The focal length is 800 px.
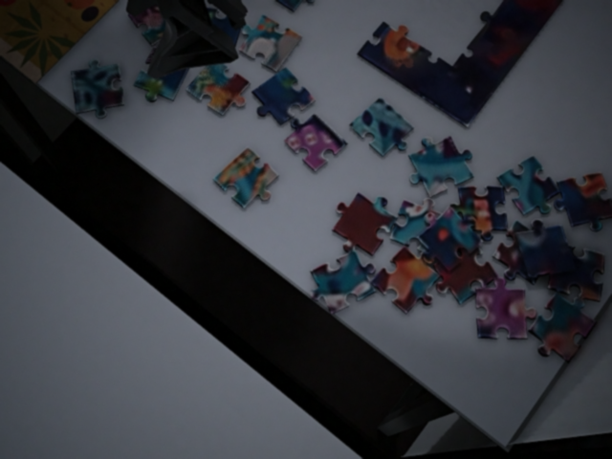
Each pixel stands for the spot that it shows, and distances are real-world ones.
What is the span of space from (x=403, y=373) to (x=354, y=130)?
0.779 meters

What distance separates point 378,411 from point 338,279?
0.763 metres

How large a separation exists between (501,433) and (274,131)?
0.350 metres

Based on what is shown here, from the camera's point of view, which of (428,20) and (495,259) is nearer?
(495,259)

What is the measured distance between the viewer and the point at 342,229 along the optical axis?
2.460 ft

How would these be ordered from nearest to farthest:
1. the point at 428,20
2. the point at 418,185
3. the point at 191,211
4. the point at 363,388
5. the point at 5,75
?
the point at 418,185 → the point at 428,20 → the point at 5,75 → the point at 363,388 → the point at 191,211

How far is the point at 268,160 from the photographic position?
77.2 centimetres

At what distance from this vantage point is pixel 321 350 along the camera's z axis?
4.819 ft

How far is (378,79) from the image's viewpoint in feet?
2.618

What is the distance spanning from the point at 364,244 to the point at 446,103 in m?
0.167

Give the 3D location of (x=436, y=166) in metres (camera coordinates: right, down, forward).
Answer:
(0.126, -0.060, 0.769)

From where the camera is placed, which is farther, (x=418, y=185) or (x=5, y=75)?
(x=5, y=75)

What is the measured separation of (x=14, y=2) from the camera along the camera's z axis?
32.10 inches

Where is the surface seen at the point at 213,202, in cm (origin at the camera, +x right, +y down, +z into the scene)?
(-8.8, -2.6, 75.9)

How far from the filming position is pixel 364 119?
30.82 inches

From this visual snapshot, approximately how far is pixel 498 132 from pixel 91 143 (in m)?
1.003

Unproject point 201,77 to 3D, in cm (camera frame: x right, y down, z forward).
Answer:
(-10.4, -15.0, 79.3)

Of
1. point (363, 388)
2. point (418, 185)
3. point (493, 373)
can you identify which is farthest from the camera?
point (363, 388)

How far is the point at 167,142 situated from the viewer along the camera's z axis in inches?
30.54

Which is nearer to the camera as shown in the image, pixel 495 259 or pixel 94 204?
pixel 495 259

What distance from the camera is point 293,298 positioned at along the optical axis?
4.908 ft

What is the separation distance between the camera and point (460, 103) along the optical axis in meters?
0.789

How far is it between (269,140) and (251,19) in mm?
134
